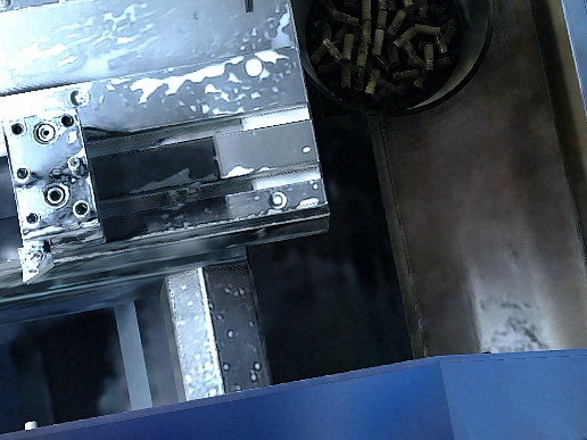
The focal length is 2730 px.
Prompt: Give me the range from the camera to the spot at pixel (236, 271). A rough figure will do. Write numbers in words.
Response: Eight feet.

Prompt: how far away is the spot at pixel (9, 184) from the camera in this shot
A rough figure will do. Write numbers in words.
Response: Seven feet.

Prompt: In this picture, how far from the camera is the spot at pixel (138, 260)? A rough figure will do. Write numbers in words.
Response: Seven feet.

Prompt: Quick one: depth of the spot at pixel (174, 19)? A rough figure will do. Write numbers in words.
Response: Seven feet.

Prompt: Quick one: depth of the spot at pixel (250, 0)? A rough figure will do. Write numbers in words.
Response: Seven feet.

